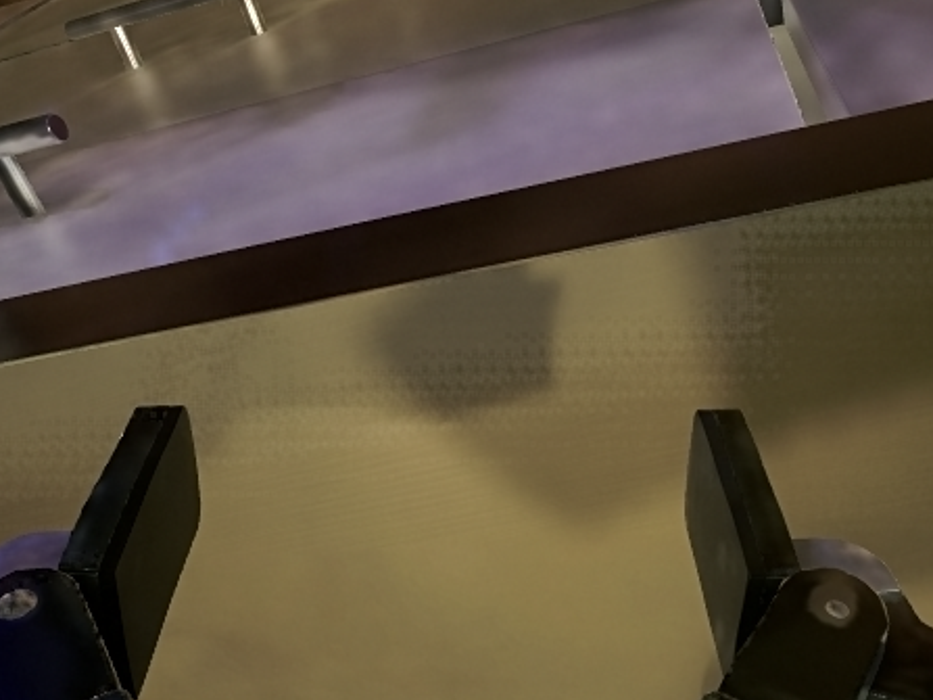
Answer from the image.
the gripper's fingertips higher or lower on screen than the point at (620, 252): lower
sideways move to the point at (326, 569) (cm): left 3.4
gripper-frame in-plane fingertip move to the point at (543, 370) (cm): right 2.1, then down 2.8
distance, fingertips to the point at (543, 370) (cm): 7.1
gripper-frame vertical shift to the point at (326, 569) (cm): down 9.6
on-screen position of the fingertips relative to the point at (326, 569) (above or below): above
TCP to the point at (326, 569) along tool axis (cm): 7.2
